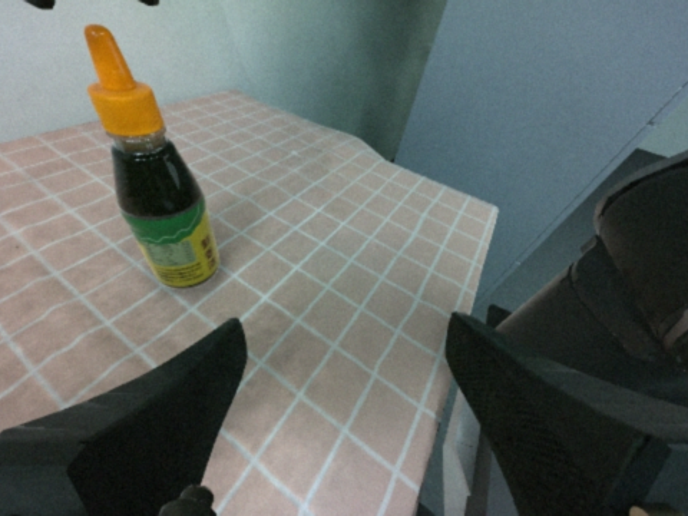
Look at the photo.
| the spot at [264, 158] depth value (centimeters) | 41.4 |
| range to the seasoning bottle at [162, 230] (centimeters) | 17.9 |
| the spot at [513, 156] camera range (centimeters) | 67.6 |
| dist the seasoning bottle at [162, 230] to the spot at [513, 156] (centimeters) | 76.6 |
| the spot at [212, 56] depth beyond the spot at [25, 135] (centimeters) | 17.7 |
